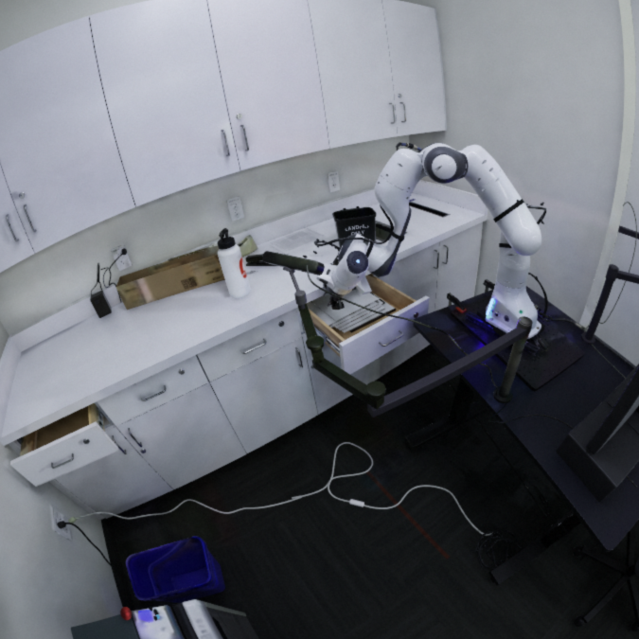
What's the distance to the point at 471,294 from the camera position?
2.09 meters from the camera.
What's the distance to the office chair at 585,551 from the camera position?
0.89 meters from the camera.
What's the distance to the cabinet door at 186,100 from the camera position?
0.96 meters from the camera.
